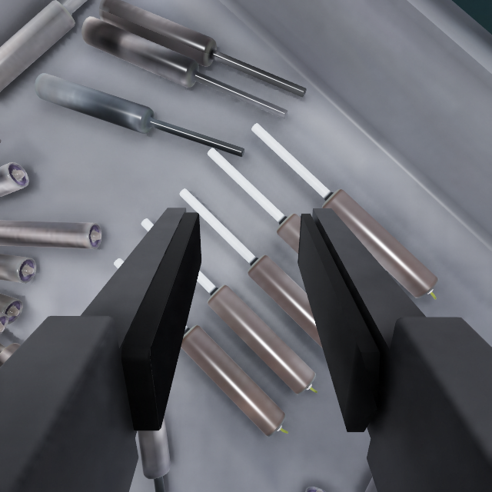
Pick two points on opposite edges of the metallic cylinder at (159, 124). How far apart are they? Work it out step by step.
True size ≈ 8.8 cm
Opposite edges: (34, 83), (243, 152)
Size in the image = √((243 - 34)² + (152 - 83)²) = 220 px
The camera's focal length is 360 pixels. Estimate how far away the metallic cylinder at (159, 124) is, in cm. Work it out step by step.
Distance from the camera = focal length · true size / size in the image = 360 · 8.8 / 220 = 14.4 cm
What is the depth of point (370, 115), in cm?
13.3
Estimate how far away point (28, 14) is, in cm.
14.7
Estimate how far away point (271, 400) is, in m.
0.14
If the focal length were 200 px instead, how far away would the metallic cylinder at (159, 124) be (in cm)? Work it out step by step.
Distance from the camera = focal length · true size / size in the image = 200 · 8.8 / 220 = 8.0 cm
